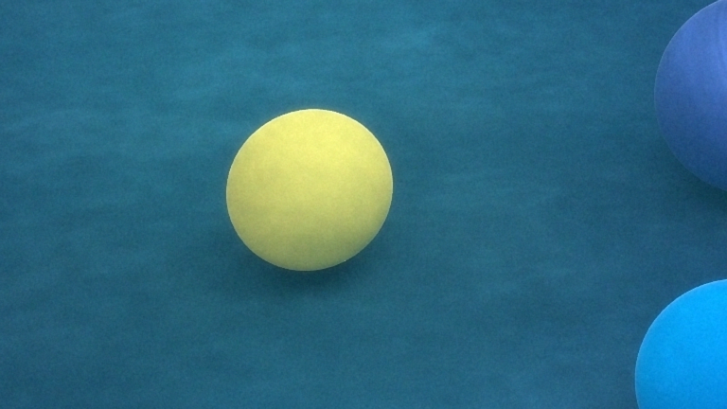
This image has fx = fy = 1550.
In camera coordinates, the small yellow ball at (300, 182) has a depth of 44.3 cm.
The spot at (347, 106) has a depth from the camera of 56.0 cm.
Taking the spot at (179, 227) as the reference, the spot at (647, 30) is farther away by 10.3 cm.
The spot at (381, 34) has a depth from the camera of 60.7 cm.
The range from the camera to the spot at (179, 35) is 61.5 cm.
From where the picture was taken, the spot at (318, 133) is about 44.9 cm away.
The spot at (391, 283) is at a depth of 46.6 cm.
